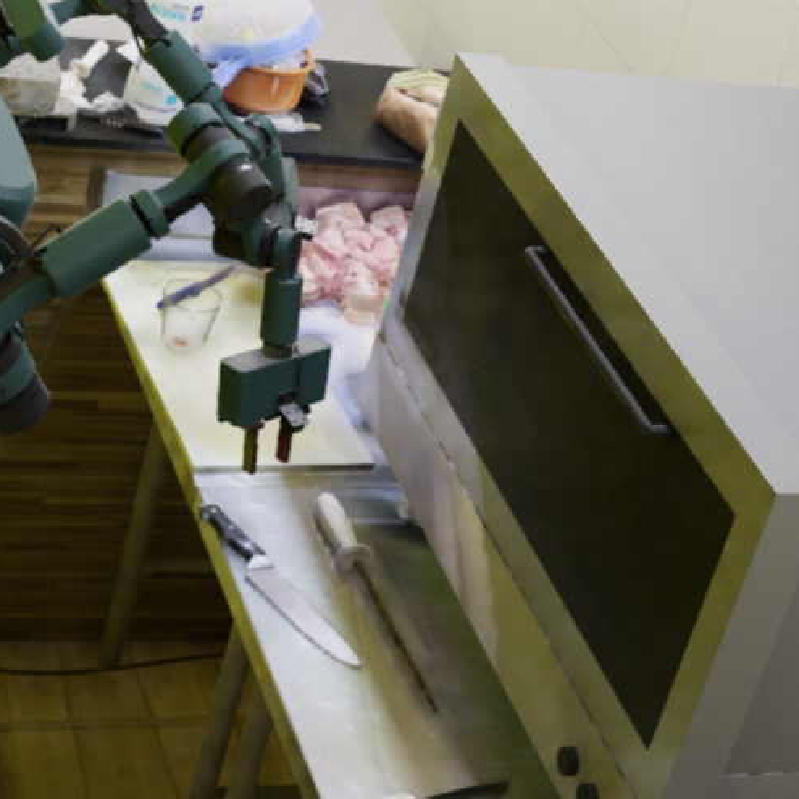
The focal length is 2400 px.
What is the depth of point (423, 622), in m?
3.019
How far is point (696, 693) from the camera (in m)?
2.335
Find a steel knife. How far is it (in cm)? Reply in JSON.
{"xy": [210, 515], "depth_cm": 308.2}
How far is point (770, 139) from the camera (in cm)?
295.4
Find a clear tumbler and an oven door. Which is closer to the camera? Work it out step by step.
Clear tumbler: pixel (196, 323), depth ≈ 338.4 cm
Oven door: pixel (509, 304), depth ≈ 277.0 cm
Comparison: 277.0 < 338.4
Closer to the camera: oven door
